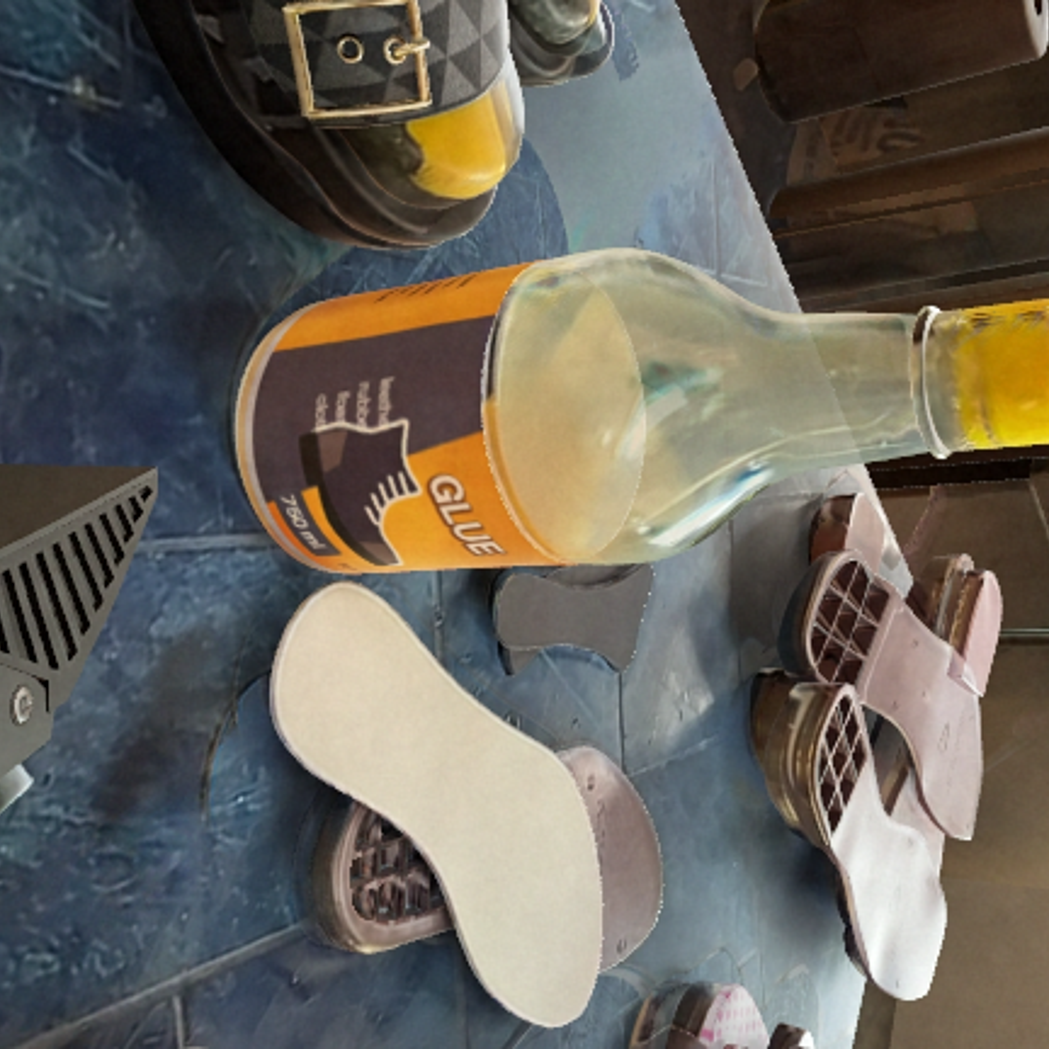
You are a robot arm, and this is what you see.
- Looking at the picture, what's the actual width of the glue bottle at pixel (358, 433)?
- 8.6 cm
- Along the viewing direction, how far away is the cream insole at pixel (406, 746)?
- 40.4 cm
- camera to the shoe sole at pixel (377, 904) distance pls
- 39.5 cm
